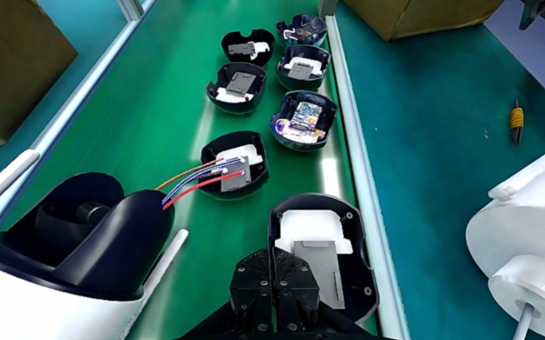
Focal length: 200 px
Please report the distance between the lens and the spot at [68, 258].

I'd say 0.138 metres.

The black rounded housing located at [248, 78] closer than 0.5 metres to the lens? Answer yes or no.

Yes.

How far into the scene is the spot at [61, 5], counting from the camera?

I'd estimate 0.583 metres.

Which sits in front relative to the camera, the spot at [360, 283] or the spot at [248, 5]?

The spot at [360, 283] is the nearer one.

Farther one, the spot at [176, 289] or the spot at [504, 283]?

The spot at [176, 289] is farther.

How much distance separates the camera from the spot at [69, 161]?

0.319 metres.

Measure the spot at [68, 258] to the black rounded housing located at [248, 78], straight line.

Around 0.349 metres.

